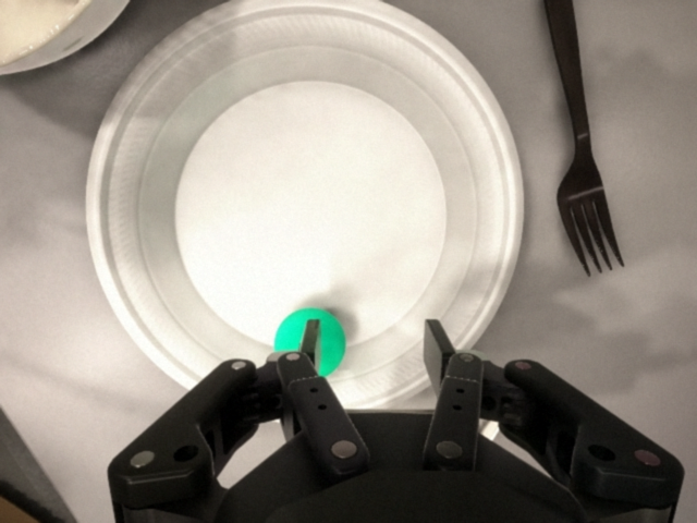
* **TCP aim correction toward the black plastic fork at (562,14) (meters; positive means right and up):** 0.099, 0.156
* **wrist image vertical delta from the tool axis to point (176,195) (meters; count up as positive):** 0.064
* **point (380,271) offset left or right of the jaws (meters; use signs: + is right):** 0.007
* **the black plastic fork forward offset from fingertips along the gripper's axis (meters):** 0.054
